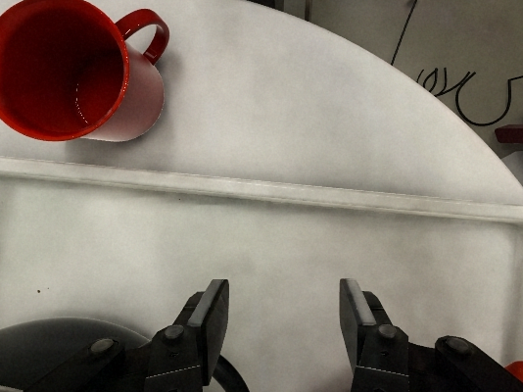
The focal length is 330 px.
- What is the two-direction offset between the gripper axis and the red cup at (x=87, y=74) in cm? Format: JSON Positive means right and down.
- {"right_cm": -17.1, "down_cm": -12.2}
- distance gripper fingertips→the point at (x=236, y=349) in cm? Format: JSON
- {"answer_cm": 17.3}
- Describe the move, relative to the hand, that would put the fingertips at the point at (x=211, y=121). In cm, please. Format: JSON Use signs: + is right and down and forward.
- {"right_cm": -6.7, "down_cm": -8.3, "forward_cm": 14.9}
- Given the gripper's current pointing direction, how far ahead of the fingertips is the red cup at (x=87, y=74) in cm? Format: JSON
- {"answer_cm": 14.8}
